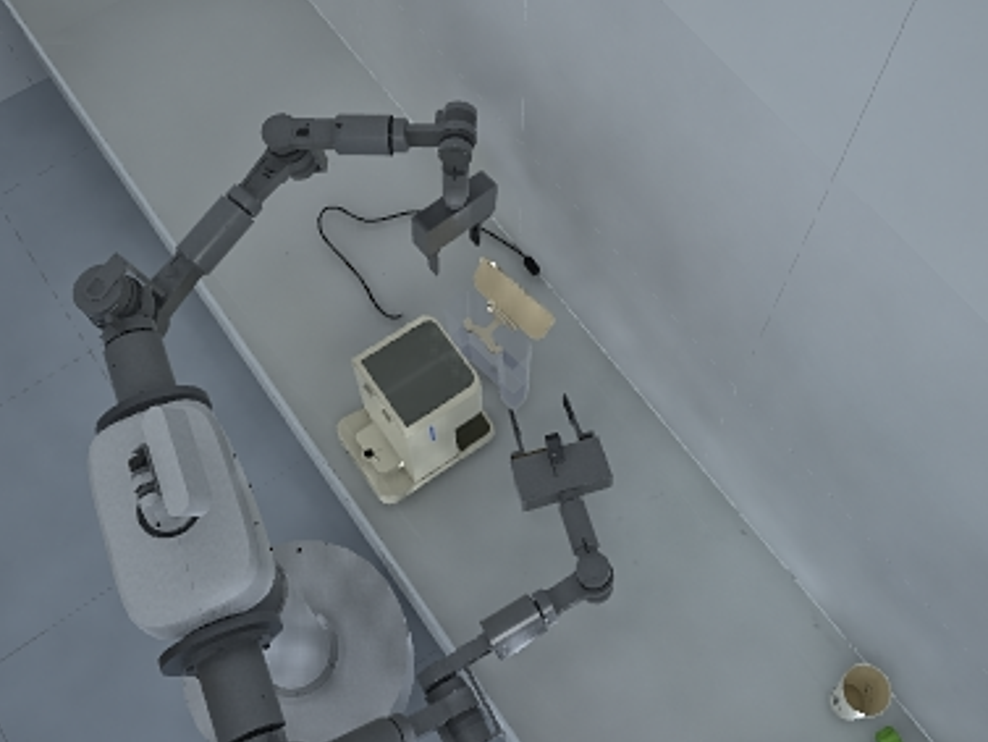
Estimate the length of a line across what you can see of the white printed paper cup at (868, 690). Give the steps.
Physical size ≈ 9.9 cm
Edge pixels: (833, 690), (890, 690)
Size in pixels = 890 - 833 = 57 px
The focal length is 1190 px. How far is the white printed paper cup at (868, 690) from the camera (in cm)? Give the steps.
Distance from the camera = focal length * physical size / size in pixels = 1190 * 9.9 / 57 = 206.7 cm
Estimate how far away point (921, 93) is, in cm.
120.1
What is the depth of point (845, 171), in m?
1.389
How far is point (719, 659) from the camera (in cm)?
218.8
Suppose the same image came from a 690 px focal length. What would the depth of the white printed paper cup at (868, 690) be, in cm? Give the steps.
Distance from the camera = focal length * physical size / size in pixels = 690 * 9.9 / 57 = 119.8 cm
